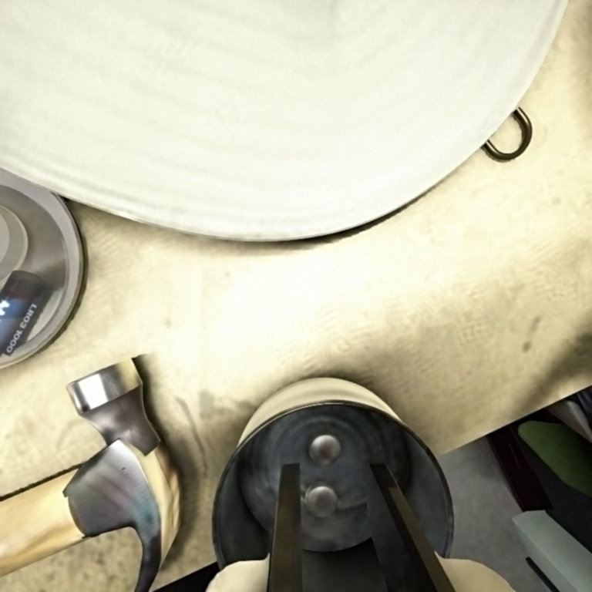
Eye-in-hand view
> How distant is the small metal hook at (512, 156) from the hammer at (126, 489)? Give it in cm. A rough figure will do. Write numbers in words.
twenty-three centimetres
> From the camera, how far is the spot at pixel (348, 236)? Give it in cm. A rough figure will do. Write numbers in words.
twelve centimetres
> checking depth order, the spot at pixel (214, 449) or the hammer at (126, 489) nearer the camera?
the hammer at (126, 489)
> From the camera, how far is the small metal hook at (512, 156)? Give it in cm. A rough figure will do. Write numbers in words.
twelve centimetres
> At what distance from the camera does the spot at pixel (295, 435) appear? Give it in cm. A rough figure will do. Write numbers in words.
twelve centimetres
> Which would the camera see as farther away: the spot at pixel (107, 466) or the spot at pixel (570, 215)?
the spot at pixel (570, 215)
